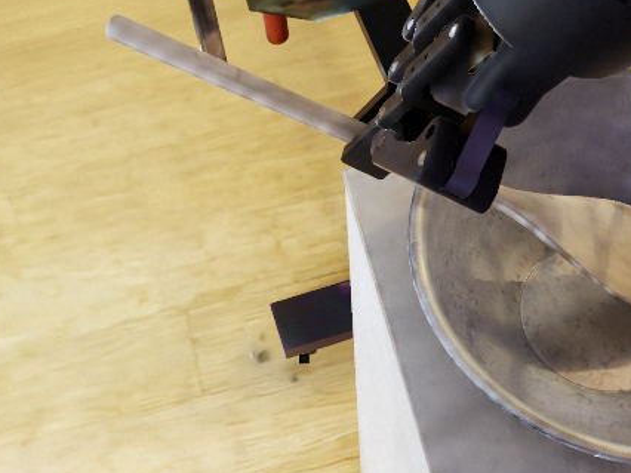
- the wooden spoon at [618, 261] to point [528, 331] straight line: 0.06 m
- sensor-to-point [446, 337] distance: 0.37 m
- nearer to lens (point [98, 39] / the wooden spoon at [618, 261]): the wooden spoon at [618, 261]
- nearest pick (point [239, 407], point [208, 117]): point [239, 407]
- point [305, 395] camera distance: 1.24 m
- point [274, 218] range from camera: 1.38 m
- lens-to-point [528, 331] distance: 0.45 m
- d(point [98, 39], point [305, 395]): 0.77 m
